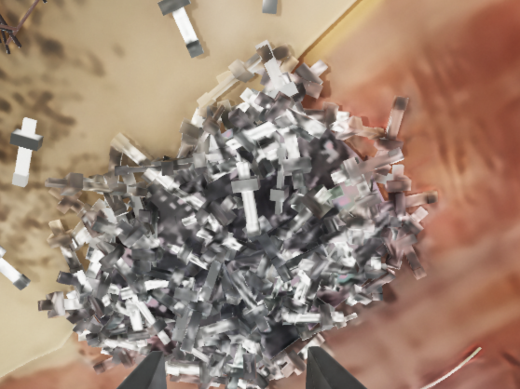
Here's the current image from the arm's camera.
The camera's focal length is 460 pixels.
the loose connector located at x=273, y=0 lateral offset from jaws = 1.0 cm to the right
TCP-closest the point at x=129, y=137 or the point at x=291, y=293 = the point at x=291, y=293
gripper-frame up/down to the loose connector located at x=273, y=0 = 8.3 cm up
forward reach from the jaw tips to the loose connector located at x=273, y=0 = 3.3 cm
